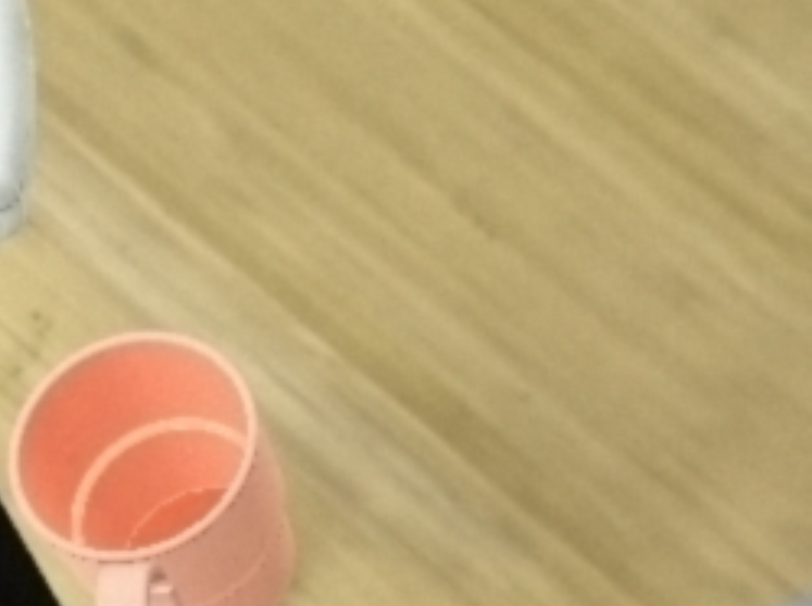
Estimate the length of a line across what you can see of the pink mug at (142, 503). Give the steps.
Actual span: about 5.7 cm
Endpoints: (58, 553), (264, 433)
Span in the image = sqrt((264 - 58)^2 + (553 - 433)^2) = 238 px
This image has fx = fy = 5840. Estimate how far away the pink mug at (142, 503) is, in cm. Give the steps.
Depth = focal length * actual span / span in the image = 5840 * 5.7 / 238 = 139.9 cm
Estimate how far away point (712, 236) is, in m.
1.457
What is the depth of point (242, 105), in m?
1.520
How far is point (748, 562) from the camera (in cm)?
140.8
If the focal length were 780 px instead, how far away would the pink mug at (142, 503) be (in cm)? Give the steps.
Depth = focal length * actual span / span in the image = 780 * 5.7 / 238 = 18.7 cm
